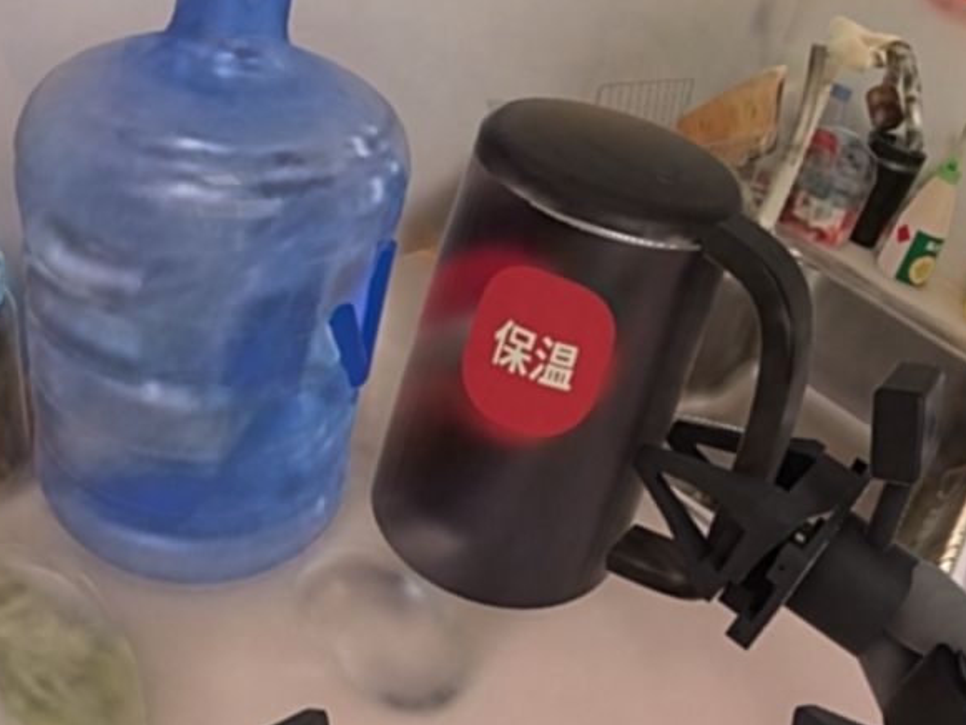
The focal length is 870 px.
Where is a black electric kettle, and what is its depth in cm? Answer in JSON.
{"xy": [494, 473], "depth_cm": 41.3}
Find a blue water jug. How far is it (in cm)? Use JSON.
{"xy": [165, 448], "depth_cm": 34.9}
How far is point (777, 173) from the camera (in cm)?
98.7
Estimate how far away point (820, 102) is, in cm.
93.1
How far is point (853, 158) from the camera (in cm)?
102.8
